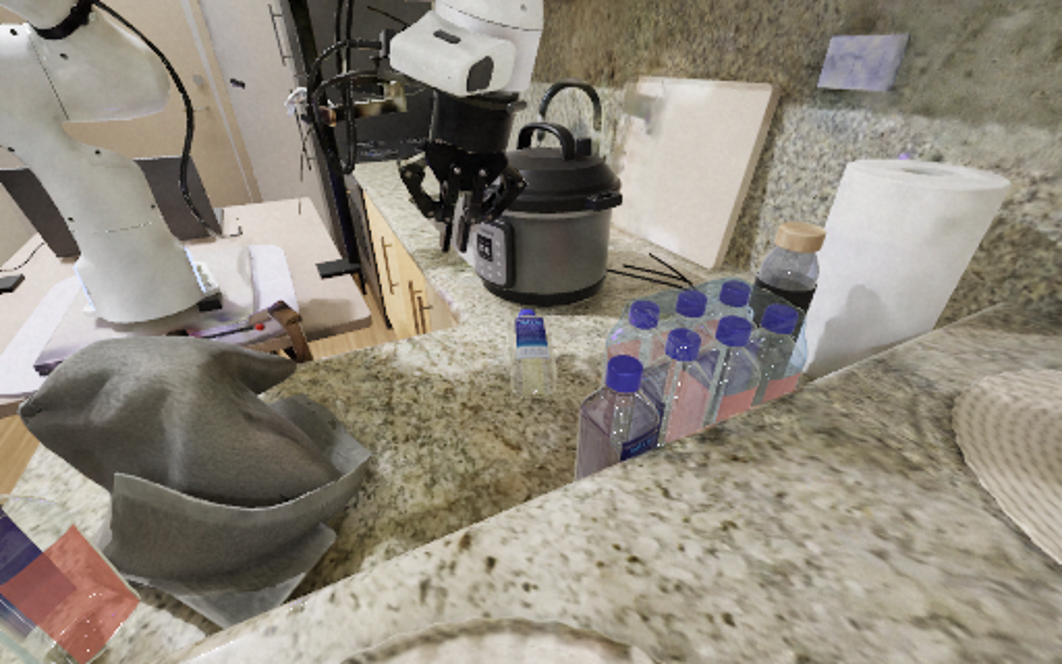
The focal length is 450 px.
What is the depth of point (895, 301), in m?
0.55
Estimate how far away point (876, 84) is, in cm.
68.2
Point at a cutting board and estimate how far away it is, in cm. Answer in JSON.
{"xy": [668, 164], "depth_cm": 104.0}
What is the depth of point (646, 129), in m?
1.09
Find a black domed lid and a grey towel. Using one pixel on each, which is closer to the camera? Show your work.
Black domed lid: at (550, 171), depth ≈ 71.6 cm
Grey towel: at (266, 494), depth ≈ 40.0 cm
Compare the depths: 40.0 < 71.6
Answer: grey towel
